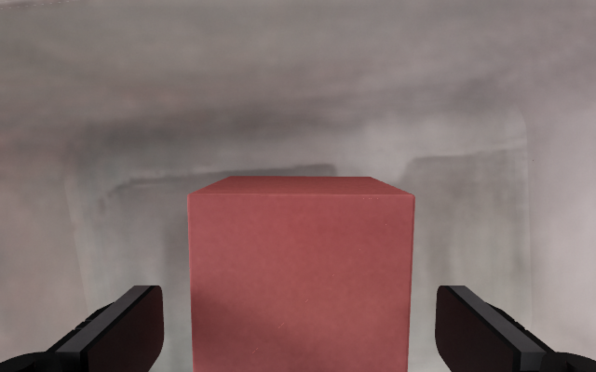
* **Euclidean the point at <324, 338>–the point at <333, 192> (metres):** 0.048
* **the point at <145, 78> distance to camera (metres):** 0.107
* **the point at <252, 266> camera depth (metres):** 0.108
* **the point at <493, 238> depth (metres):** 0.176
